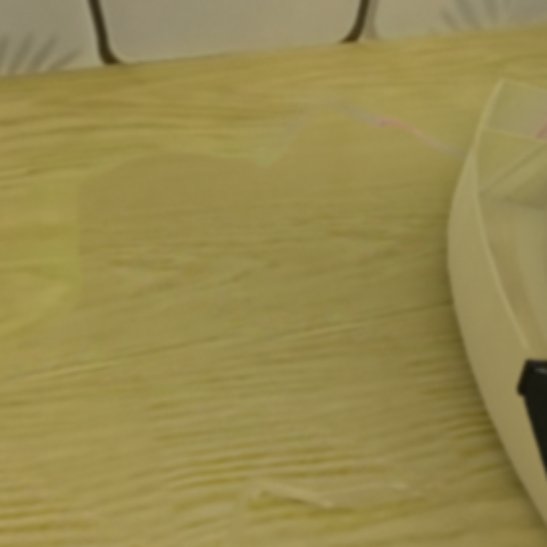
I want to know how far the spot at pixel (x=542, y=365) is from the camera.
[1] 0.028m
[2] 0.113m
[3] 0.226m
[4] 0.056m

2

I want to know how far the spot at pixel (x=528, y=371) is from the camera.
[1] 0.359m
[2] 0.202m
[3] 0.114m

3

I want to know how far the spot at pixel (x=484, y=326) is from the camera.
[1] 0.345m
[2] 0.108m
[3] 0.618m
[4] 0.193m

1

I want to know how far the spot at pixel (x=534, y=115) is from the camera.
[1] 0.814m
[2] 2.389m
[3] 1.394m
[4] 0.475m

4

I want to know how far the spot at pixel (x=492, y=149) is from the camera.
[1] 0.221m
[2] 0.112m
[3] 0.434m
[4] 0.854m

3

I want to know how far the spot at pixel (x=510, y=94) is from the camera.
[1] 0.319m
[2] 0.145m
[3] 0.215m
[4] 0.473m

4

